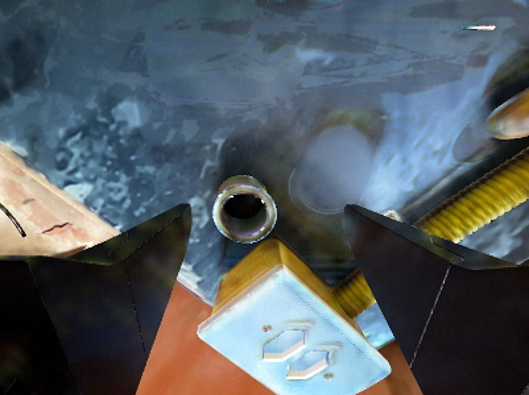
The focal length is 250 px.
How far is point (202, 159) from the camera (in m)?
0.173
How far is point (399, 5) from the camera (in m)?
0.138
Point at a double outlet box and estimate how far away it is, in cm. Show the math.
Location: (315, 345)
Edge pixels: (252, 377), (333, 297)
Apparent span = √((333 - 252)² + (377 - 297)²) = 114 px
True span ≈ 7.8 cm
Distance = focal length × true span / apparent span = 250 × 7.8 / 114 = 17.1 cm
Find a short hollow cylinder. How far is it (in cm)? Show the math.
Location: (234, 229)
Edge pixels: (220, 186), (268, 234)
Apparent span = √((268 - 220)² + (234 - 186)²) = 68 px
True span ≈ 4.6 cm
Distance = focal length × true span / apparent span = 250 × 4.6 / 68 = 16.9 cm
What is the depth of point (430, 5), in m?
0.138
